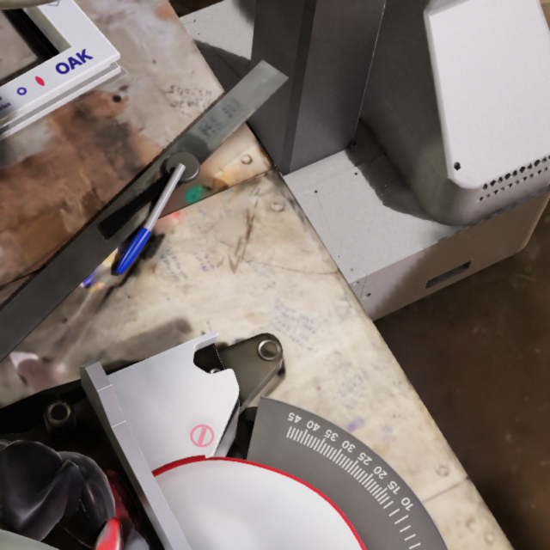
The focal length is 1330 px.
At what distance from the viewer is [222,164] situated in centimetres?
128.1

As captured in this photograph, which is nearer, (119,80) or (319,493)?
(319,493)

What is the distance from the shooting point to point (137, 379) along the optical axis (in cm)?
107.8

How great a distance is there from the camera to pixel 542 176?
1.847 meters

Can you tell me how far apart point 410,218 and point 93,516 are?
0.985m

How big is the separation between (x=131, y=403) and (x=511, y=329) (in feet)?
3.629

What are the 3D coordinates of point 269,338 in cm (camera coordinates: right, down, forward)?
(-0.5, 5.6, 117.8)

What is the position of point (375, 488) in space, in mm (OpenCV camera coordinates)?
(83, 176, 1096)

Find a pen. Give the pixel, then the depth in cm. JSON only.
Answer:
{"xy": [168, 186], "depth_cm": 123.5}

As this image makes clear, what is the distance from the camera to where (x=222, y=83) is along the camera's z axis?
76.00 inches

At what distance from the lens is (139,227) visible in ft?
4.090

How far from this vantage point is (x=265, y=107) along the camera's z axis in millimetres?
1817

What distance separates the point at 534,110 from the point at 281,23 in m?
0.380

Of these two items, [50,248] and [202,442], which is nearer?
[202,442]

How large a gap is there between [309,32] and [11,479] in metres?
0.834

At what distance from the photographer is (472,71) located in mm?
1750

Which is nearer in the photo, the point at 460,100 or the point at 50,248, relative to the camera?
the point at 50,248

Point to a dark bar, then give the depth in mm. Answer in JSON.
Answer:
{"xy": [111, 222], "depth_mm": 1221}

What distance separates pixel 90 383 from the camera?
1.016 m
